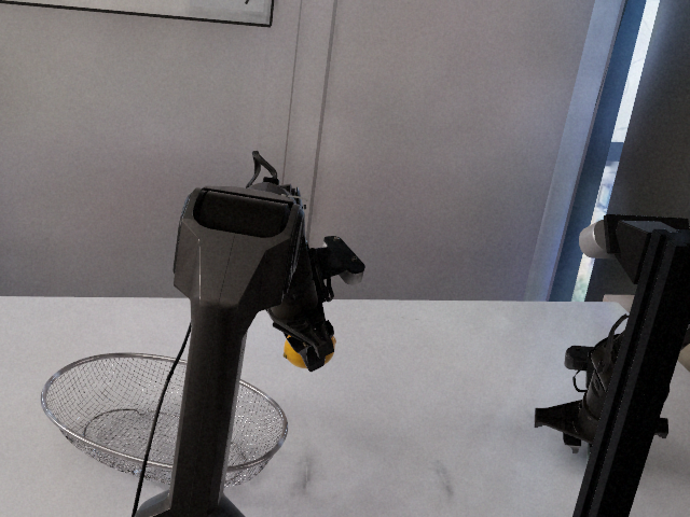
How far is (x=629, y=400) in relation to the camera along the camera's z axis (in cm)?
69.6

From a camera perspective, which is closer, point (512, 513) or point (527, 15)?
point (512, 513)

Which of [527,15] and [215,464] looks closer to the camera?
[215,464]

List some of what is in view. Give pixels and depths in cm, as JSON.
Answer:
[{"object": "silver wire mesh basket", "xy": [146, 355], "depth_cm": 124.4}]

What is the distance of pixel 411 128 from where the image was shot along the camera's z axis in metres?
1.98

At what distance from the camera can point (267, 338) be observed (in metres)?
1.47

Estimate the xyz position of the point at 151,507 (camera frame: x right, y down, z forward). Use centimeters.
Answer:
(-15.8, 20.4, 76.8)

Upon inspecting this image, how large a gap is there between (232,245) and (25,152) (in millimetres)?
1220

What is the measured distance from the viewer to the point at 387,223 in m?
2.06

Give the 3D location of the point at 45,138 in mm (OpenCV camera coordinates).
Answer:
(-580, -233, 1819)

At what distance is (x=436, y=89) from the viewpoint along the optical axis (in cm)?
195.1

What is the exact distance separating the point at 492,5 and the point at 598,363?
3.449ft

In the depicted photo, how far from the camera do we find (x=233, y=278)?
0.73 meters

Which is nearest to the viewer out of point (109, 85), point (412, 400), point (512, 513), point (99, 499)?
point (99, 499)

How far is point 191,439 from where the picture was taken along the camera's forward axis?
2.442 ft

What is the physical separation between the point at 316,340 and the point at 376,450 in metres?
0.23

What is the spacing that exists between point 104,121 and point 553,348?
3.134 ft

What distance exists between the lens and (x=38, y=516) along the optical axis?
1041 millimetres
